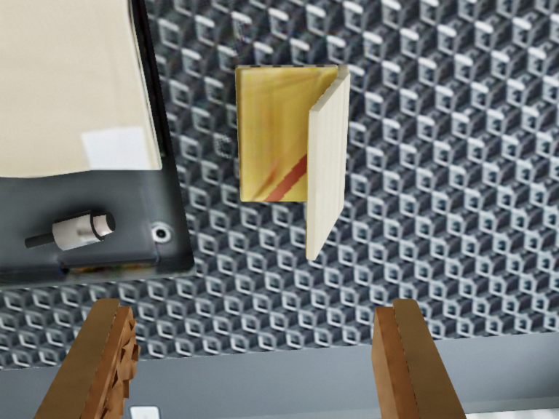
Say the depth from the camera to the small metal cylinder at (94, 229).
~18.7 cm
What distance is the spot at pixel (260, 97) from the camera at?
~16.4 cm
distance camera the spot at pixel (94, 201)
~19.2 cm
